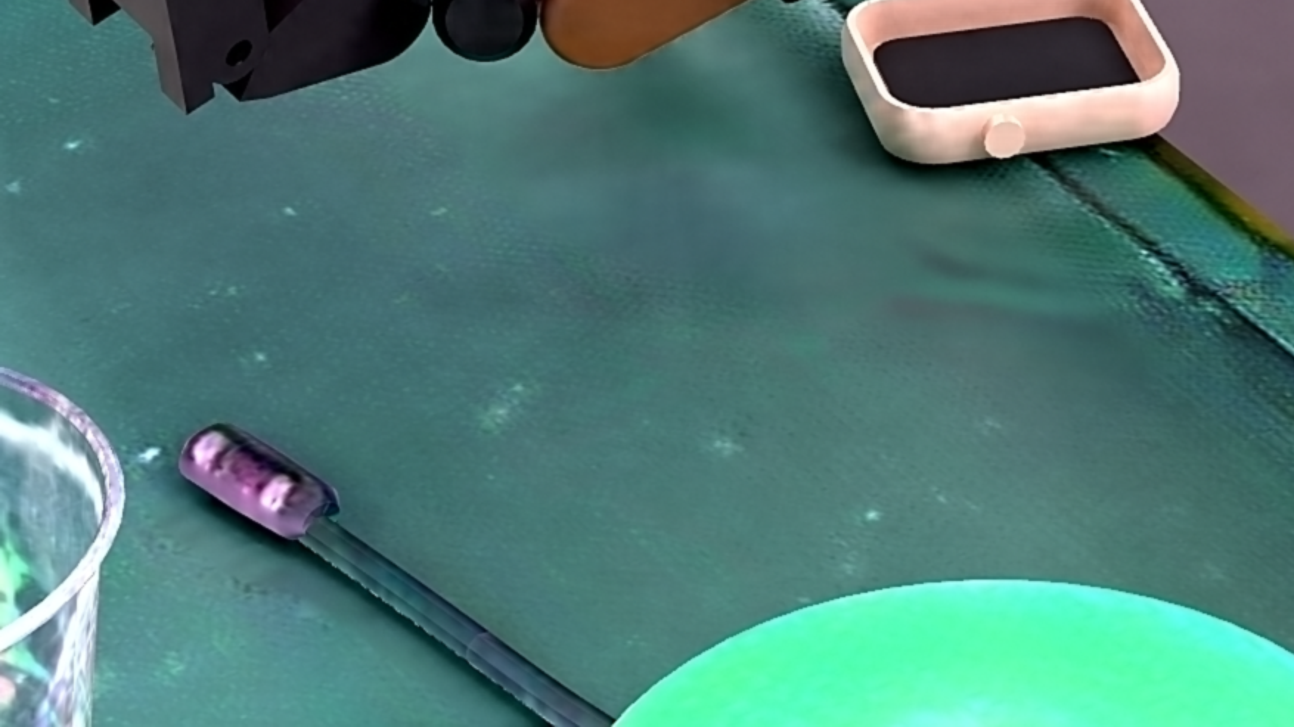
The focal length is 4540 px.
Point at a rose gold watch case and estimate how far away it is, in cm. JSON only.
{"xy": [921, 105], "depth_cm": 65.5}
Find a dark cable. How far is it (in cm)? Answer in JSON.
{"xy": [229, 460], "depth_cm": 57.7}
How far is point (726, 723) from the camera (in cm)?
41.0
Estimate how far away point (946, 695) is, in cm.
41.2
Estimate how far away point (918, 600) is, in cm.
42.5
